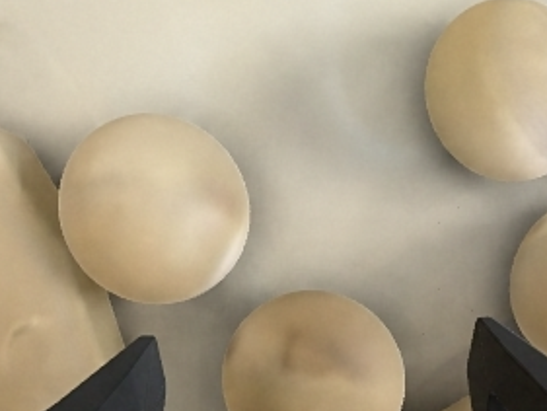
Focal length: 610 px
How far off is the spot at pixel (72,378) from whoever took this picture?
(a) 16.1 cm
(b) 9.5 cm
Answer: a
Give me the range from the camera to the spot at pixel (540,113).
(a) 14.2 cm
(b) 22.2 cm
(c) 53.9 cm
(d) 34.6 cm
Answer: a
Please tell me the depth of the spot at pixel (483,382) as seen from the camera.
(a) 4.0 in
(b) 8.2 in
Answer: a
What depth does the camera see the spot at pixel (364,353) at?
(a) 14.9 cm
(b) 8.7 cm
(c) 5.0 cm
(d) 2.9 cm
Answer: a
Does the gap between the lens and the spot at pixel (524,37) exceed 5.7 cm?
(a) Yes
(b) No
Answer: a
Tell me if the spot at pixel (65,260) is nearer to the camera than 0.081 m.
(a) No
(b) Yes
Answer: a
